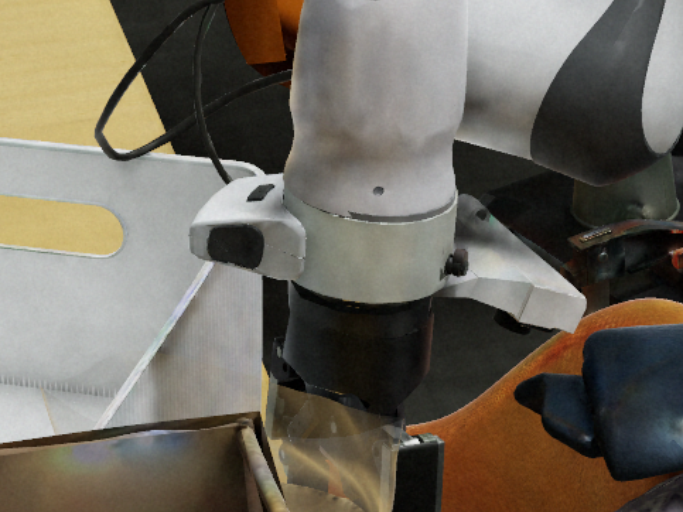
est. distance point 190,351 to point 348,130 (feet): 0.7
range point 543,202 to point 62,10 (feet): 1.5
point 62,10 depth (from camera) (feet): 9.7
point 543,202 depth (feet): 8.7
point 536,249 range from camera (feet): 8.6
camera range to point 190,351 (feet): 7.5
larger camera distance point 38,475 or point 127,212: point 127,212
